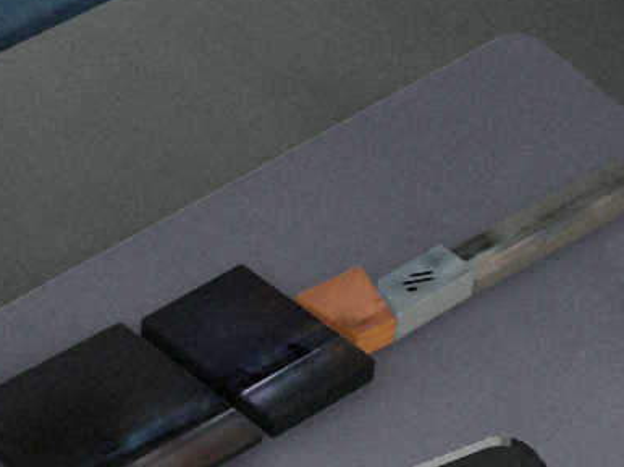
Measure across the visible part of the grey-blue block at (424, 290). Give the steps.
True size ≈ 5.6 cm
Edge pixels: (409, 263), (439, 314)
Apparent size = √((439 − 409)² + (314 − 263)²) = 59 px
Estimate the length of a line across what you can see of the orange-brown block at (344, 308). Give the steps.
True size ≈ 8.1 cm
Edge pixels: (326, 281), (373, 350)
Apparent size = √((373 − 326)² + (350 − 281)²) = 83 px
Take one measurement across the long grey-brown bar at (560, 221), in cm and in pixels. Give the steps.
True size ≈ 5.2 cm
Edge pixels: (547, 197), (571, 242)
Apparent size = √((571 − 547)² + (242 − 197)²) = 51 px
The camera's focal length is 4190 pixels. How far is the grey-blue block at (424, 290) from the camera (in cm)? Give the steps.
Depth = focal length × true size ÷ apparent size = 4190 × 5.6 ÷ 59 = 397.7 cm
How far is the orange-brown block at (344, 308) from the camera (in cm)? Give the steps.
Depth = focal length × true size ÷ apparent size = 4190 × 8.1 ÷ 83 = 408.9 cm
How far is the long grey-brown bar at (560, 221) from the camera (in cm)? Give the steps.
Depth = focal length × true size ÷ apparent size = 4190 × 5.2 ÷ 51 = 427.2 cm
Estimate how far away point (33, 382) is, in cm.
385.7
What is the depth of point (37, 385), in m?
3.854
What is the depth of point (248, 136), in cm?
442.8
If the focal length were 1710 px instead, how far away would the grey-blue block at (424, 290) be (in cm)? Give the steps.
Depth = focal length × true size ÷ apparent size = 1710 × 5.6 ÷ 59 = 162.3 cm
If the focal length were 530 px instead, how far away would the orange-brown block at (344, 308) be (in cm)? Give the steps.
Depth = focal length × true size ÷ apparent size = 530 × 8.1 ÷ 83 = 51.7 cm
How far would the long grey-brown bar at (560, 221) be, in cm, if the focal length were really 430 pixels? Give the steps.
Depth = focal length × true size ÷ apparent size = 430 × 5.2 ÷ 51 = 43.8 cm
